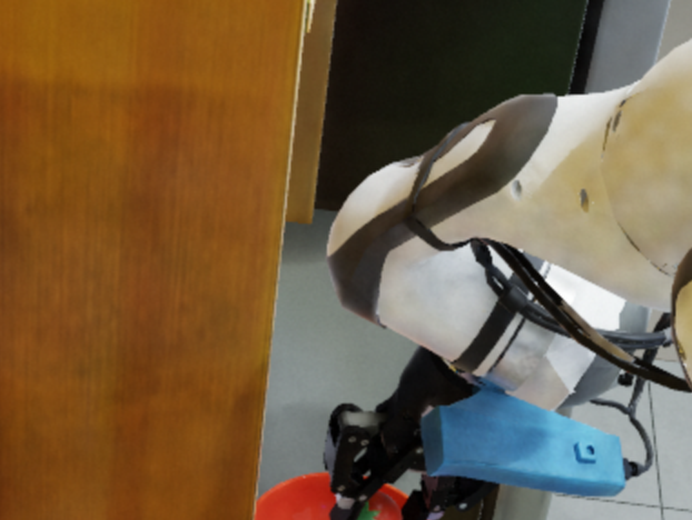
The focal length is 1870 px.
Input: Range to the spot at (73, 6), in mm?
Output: 969 millimetres.
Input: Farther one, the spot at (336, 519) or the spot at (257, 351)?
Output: The spot at (336, 519).
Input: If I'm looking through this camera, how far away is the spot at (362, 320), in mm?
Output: 1631 millimetres.
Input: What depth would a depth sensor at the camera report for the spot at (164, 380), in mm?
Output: 1109 millimetres.
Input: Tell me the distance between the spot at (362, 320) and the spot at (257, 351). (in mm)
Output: 543 millimetres.
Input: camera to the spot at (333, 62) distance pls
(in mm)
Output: 1691 millimetres.
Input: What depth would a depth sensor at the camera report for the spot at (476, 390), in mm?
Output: 1166 millimetres.
